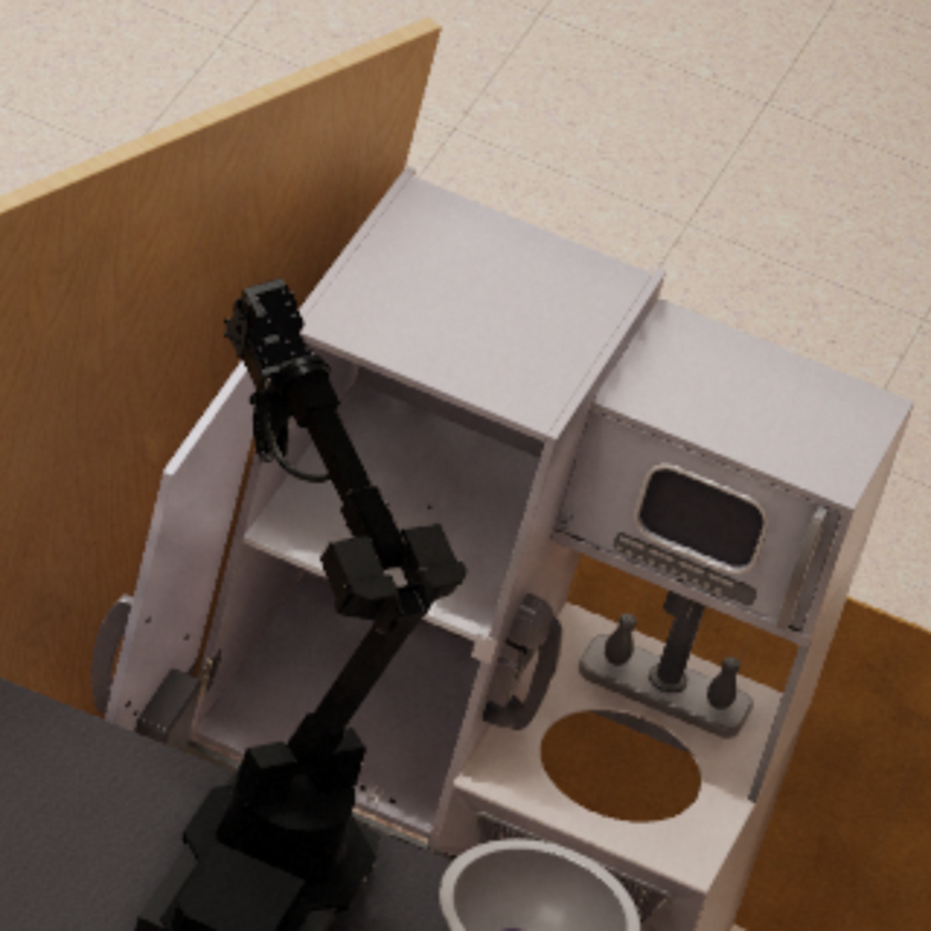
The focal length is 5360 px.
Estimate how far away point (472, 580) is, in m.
4.82
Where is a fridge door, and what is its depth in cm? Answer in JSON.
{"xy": [187, 504], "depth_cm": 458.9}
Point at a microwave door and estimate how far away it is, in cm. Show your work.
Position in the image: (688, 493)
Edges: (573, 472), (819, 574)
Size in pixels = √((819 − 573)² + (574 − 472)²) = 266 px
Physical size ≈ 23.7 cm
Depth = focal length × physical size ÷ size in pixels = 5360 × 23.7 ÷ 266 = 477.6 cm
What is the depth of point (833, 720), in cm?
526.3
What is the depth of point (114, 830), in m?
4.51
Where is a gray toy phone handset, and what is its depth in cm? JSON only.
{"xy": [516, 711], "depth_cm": 484.7}
